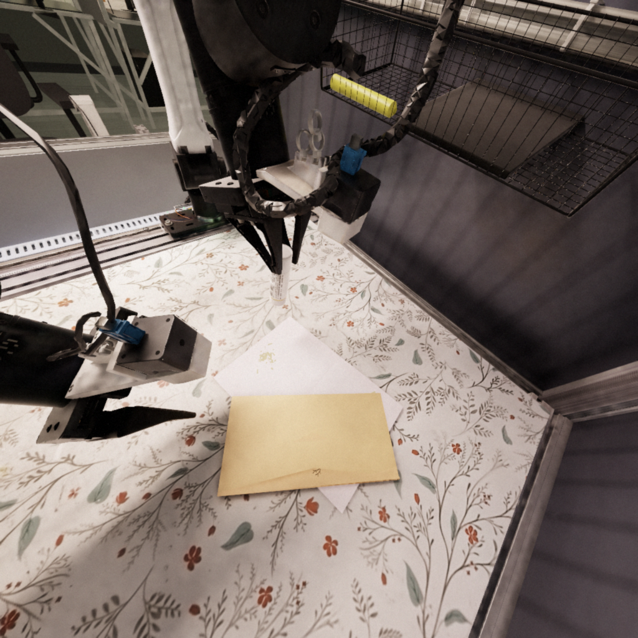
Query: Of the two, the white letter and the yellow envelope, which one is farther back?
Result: the white letter
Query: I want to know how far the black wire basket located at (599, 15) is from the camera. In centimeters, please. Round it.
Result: 22 cm
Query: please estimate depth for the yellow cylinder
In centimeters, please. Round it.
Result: 31 cm
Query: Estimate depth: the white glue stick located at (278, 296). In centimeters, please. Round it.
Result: 31 cm
